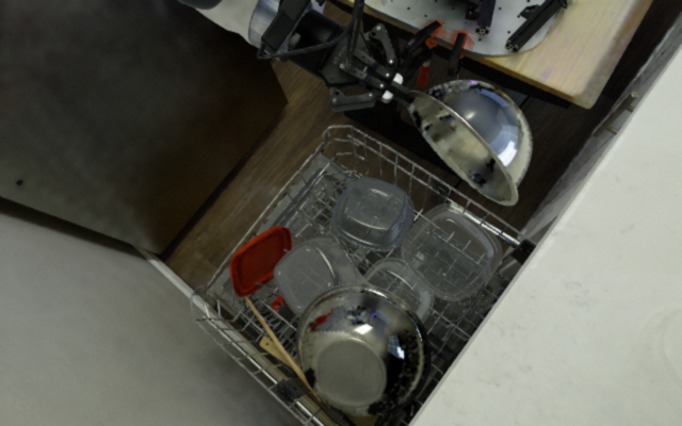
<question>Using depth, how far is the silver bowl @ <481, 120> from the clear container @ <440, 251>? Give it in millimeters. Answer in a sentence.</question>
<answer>distance from the silver bowl @ <481, 120> to the clear container @ <440, 251> is roughly 393 mm</answer>
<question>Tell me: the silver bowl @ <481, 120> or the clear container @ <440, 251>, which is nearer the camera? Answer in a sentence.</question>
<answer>Between the silver bowl @ <481, 120> and the clear container @ <440, 251>, the one closer to the camera is the silver bowl.</answer>
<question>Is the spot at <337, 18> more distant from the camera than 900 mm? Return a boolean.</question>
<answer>true</answer>
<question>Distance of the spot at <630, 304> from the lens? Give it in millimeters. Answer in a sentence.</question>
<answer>The spot at <630, 304> sits 566 mm from the camera.</answer>
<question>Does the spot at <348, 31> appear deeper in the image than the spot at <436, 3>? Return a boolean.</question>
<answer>false</answer>
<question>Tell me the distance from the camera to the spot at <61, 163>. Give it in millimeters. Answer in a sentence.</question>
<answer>The camera depth at the spot at <61, 163> is 1020 mm.</answer>
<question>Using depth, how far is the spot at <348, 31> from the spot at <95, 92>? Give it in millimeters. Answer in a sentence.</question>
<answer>The actual distance between the spot at <348, 31> and the spot at <95, 92> is close to 727 mm.</answer>
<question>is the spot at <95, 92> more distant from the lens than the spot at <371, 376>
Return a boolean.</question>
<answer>true</answer>
